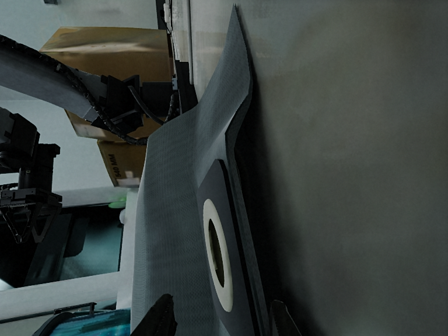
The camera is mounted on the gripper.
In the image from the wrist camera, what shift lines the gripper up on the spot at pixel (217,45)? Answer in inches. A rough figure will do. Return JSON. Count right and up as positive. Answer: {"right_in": 0, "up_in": 4}
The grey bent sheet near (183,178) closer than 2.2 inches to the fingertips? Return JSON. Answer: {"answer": false}
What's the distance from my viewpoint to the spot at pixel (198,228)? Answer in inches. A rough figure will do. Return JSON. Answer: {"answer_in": 8}
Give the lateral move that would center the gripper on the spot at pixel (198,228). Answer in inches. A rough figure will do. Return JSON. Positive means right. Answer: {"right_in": -1}
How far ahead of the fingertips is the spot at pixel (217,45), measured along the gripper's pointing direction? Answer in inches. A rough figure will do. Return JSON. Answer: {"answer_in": 6}
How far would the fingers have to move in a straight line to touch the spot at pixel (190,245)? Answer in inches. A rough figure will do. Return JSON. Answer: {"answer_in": 4}
